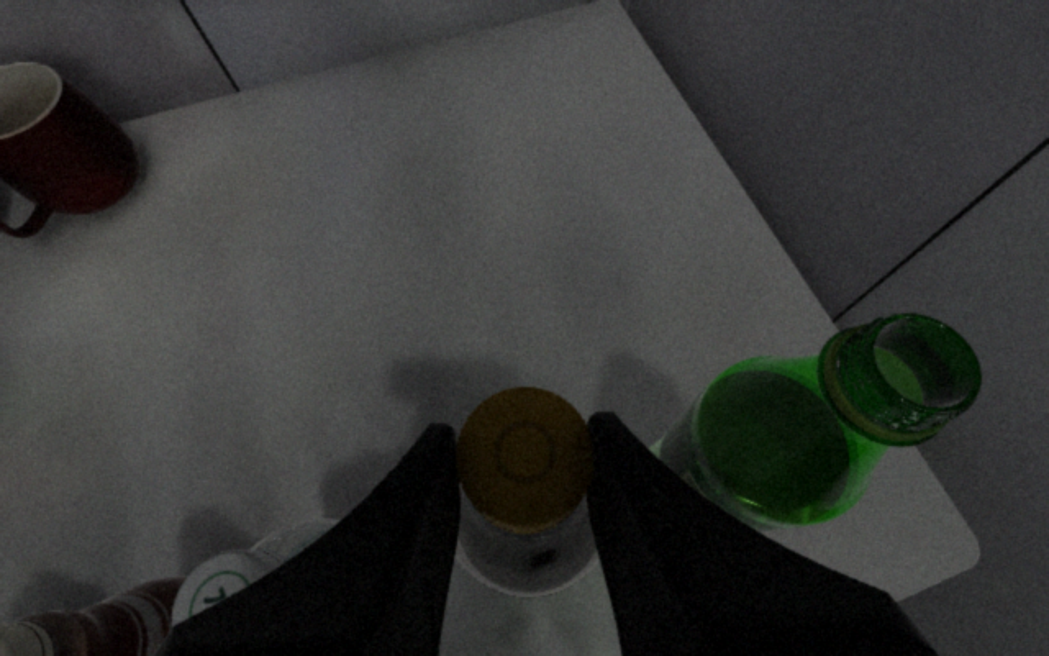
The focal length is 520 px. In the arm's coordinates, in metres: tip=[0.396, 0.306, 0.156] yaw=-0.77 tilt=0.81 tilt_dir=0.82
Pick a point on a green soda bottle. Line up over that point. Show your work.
Green soda bottle: at (841, 428)
Going straight down, the gripper lands at: (529, 500)
Gap right in the picture ≈ 0.084 m
Gap up in the picture ≈ 0.005 m
Picture right, in the arm's axes = (cos(yaw), sin(yaw)) = (cos(-0.77), sin(-0.77)) = (0.718, -0.696)
Picture up, in the arm's axes = (-sin(yaw), cos(yaw)) = (0.696, 0.718)
Move = gap right × picture right + gap up × picture up = 0.084 × (0.718, -0.696) + 0.005 × (0.696, 0.718) = (0.064, -0.055) m
New position = tip + move = (0.396, 0.306) + (0.064, -0.055) = (0.460, 0.251) m
Length of the move = √(0.064² + (-0.055)²) = 0.084 m
Already lined up (within 0.02 m)? 0.084 ≥ 0.02, so no
